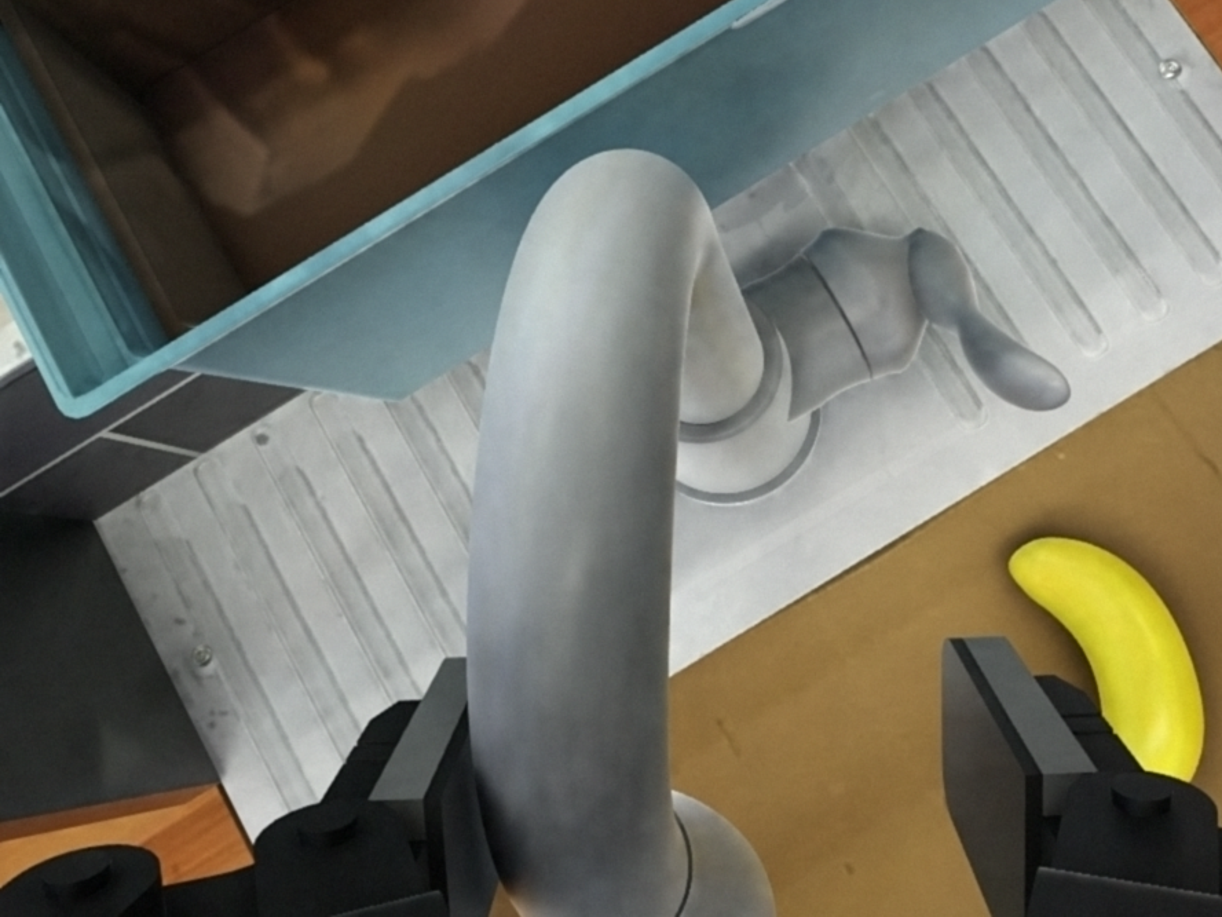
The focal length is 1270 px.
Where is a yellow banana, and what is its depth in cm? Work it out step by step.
Pixel: (1173, 731)
Edge pixels: (1055, 538), (1198, 761)
Size in pixels = sqrt((1198 - 1055)**2 + (761 - 538)**2) = 265 px
Physical size ~ 7.6 cm
Depth = focal length * physical size / size in pixels = 1270 * 7.6 / 265 = 36.4 cm
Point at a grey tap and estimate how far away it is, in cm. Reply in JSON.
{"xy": [558, 511], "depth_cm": 11.5}
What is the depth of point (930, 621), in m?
0.42
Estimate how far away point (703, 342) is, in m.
0.20
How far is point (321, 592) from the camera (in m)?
0.34
